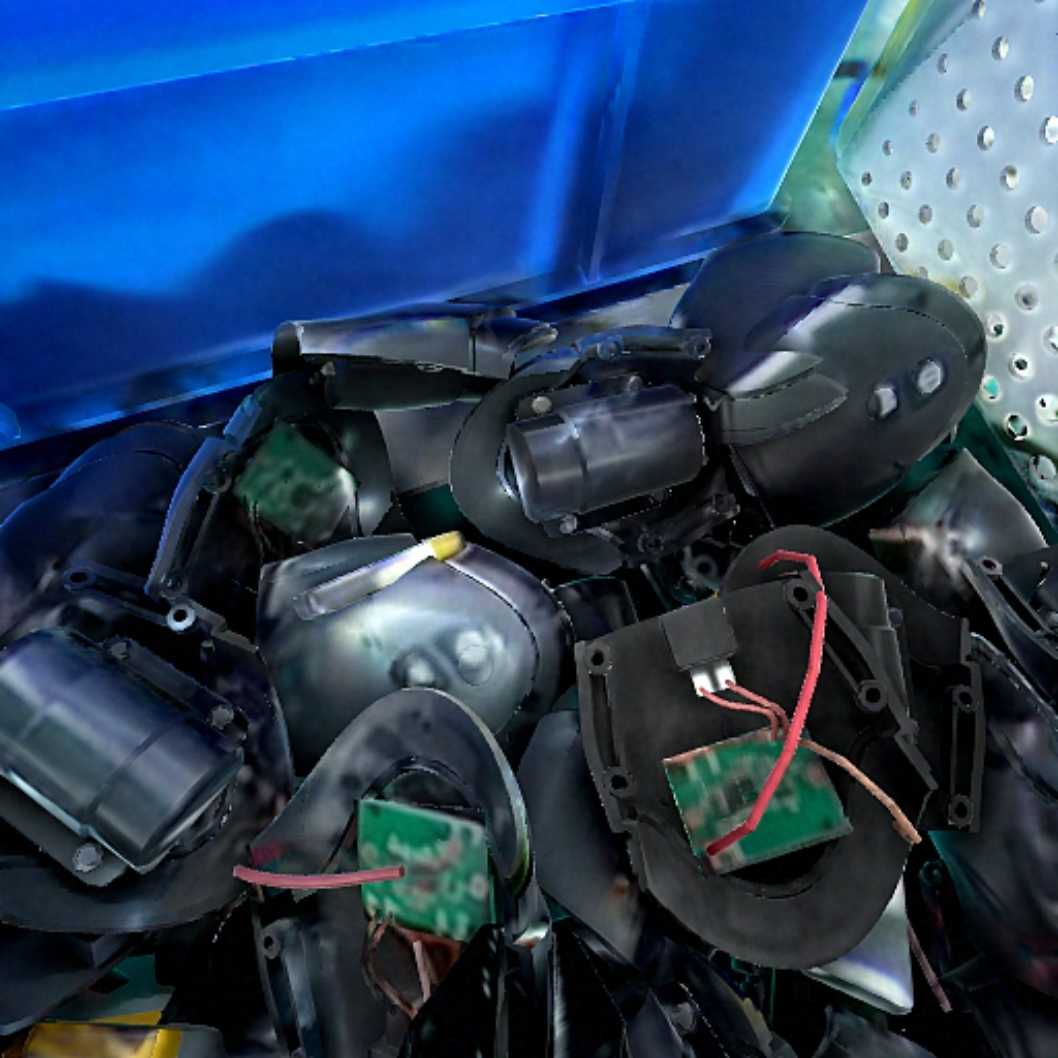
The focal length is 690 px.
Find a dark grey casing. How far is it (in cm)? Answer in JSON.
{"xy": [480, 352], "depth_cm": 13.4}
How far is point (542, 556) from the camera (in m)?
0.153
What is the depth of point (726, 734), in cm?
12.6
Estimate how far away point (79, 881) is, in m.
0.109
